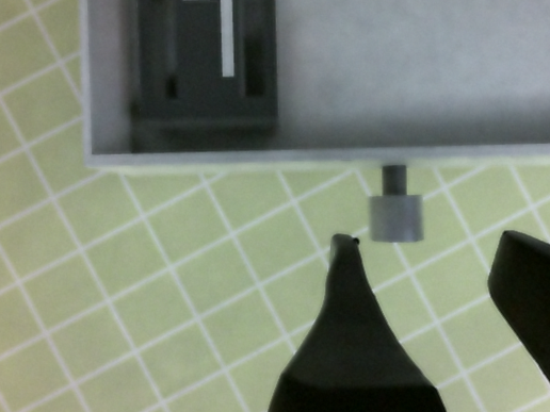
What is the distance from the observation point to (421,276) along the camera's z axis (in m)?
0.250

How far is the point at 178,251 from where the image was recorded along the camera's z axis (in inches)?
9.95

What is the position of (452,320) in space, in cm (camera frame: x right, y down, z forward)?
(12.1, 7.8, 25.0)

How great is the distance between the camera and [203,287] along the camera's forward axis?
0.253 meters

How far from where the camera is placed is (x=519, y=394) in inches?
9.80

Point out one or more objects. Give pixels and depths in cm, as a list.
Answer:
- pedal (211,48): 14.0 cm

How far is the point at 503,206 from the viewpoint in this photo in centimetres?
24.8

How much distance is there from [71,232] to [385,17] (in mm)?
231

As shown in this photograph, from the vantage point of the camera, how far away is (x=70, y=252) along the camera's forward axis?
0.255 metres

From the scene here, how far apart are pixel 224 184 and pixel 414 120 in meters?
0.136

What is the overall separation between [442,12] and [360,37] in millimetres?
37

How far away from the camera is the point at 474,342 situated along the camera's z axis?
0.818 ft

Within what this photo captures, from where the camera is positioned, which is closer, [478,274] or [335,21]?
[335,21]

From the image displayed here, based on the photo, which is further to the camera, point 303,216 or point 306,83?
point 303,216

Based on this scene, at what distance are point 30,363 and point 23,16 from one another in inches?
9.24

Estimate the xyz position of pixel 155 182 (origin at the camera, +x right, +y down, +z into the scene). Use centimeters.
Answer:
(-8.1, -1.6, 25.3)

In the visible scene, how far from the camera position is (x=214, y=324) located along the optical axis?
253mm

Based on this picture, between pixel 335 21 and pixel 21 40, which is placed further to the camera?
pixel 21 40
